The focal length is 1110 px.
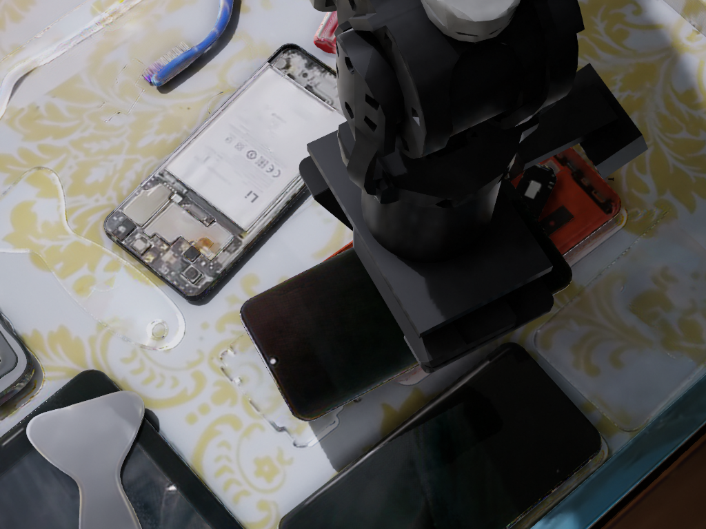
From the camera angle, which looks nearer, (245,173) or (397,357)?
(397,357)

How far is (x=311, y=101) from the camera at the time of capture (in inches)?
25.94

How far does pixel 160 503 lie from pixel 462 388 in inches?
6.54

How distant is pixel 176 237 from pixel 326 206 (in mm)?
127

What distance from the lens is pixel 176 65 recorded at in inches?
26.28

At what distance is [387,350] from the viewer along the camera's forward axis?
0.561 m

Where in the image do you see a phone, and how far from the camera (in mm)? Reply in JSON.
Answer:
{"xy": [285, 103], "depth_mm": 658}

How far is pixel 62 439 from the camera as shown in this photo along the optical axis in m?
0.570

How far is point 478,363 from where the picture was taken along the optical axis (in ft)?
1.939

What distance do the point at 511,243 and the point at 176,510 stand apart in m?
0.220

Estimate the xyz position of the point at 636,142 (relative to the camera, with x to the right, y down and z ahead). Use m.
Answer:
(0.125, -0.053, 0.488)

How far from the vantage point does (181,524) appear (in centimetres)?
55.4

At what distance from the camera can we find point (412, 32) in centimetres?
34.0

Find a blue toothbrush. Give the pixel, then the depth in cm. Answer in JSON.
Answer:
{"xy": [173, 61], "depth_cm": 66.7}

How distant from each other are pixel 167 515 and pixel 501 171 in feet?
0.853

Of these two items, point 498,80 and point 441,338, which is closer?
point 498,80

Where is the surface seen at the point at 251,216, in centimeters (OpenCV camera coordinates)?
(-5.7, -2.7, 62.8)

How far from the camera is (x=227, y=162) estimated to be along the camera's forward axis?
2.108ft

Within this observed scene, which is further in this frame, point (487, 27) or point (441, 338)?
point (441, 338)
